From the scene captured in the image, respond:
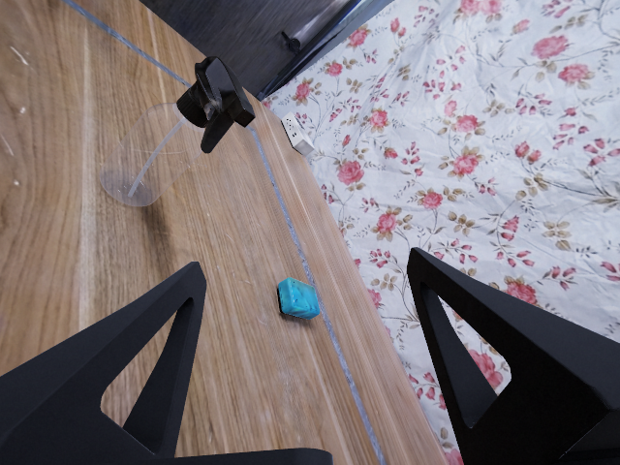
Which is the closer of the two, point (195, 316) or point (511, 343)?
point (511, 343)

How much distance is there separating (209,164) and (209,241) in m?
0.167

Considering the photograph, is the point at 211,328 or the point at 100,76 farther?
the point at 100,76

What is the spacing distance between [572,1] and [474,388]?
40.06 inches

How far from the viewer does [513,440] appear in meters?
0.065

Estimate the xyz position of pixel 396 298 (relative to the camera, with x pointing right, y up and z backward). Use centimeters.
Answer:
(22.4, -17.1, -71.5)

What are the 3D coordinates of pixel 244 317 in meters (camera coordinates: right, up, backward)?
(-0.082, -0.107, -0.355)

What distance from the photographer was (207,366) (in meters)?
0.282

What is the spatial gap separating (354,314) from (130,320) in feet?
1.869

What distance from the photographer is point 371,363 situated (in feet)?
1.795

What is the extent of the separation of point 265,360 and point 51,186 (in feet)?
0.922

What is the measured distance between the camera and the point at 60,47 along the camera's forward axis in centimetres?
35.8

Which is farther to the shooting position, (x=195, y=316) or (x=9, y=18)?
(x=9, y=18)

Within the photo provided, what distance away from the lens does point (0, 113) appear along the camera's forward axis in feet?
0.850

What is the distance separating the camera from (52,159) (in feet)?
0.898

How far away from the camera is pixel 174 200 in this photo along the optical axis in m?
0.371

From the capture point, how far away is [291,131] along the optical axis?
36.42 inches

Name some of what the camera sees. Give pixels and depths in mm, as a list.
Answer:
- black spray nozzle (208, 109): 245 mm
- white power socket box (299, 139): 896 mm
- small turquoise block (288, 292): 412 mm
- clear dispenser bottle (155, 148): 262 mm
